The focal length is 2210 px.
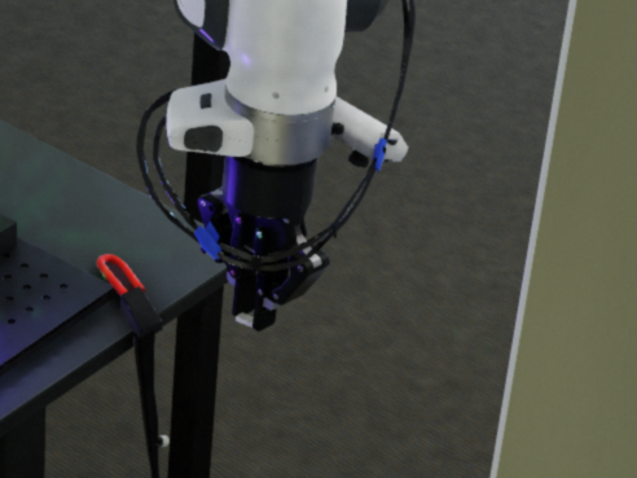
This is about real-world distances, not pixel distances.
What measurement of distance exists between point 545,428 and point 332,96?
26.60 inches

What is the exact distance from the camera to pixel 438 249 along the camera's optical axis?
344.2 cm

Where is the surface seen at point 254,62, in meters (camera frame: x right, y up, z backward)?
(-0.049, 0.136, -1.701)

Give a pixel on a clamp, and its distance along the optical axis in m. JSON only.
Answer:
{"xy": [122, 280], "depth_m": 1.991}

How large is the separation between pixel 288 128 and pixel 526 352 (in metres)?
0.66

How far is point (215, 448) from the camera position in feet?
9.88

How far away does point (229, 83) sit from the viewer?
5.695 ft

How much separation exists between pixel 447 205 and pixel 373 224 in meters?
0.14

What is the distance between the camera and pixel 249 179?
1762 millimetres

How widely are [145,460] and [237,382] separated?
213 millimetres

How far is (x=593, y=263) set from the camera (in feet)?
3.40

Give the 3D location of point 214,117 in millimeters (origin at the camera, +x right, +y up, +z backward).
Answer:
(-82, 95, -1736)

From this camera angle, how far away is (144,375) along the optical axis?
6.422 ft

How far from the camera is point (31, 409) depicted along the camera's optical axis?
1865mm

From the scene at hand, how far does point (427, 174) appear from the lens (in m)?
3.62
